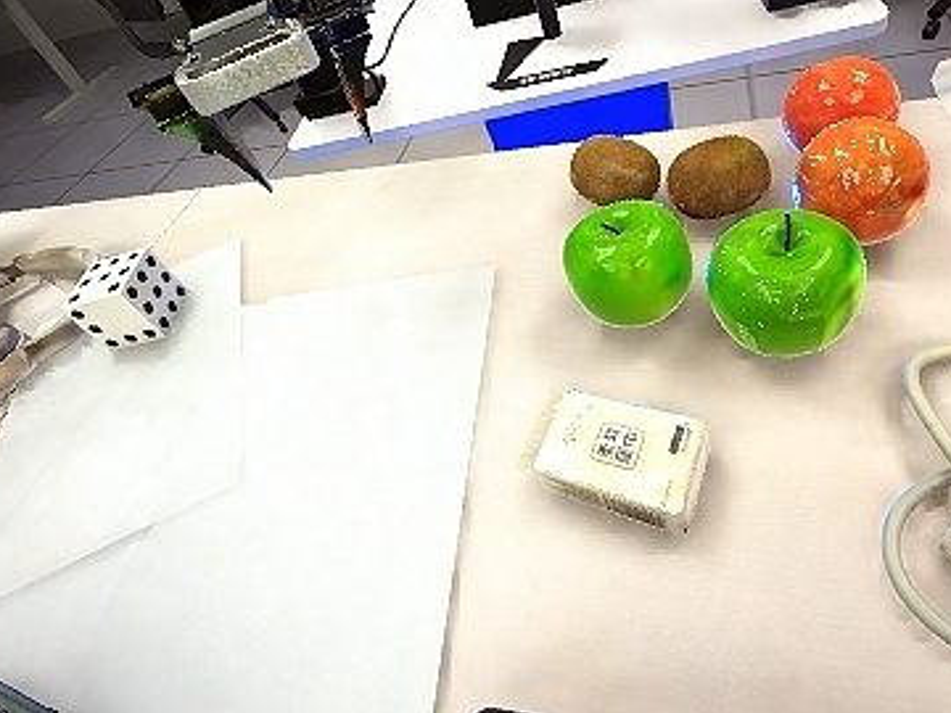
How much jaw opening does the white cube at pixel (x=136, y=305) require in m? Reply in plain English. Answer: I'd put it at 0.088 m.
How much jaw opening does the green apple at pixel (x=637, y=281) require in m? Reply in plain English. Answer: I'd put it at 0.076 m.
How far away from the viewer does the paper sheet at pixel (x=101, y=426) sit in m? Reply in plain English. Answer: I'd say 0.463 m.
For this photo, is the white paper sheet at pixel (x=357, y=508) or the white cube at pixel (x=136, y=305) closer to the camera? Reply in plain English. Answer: That would be the white paper sheet.
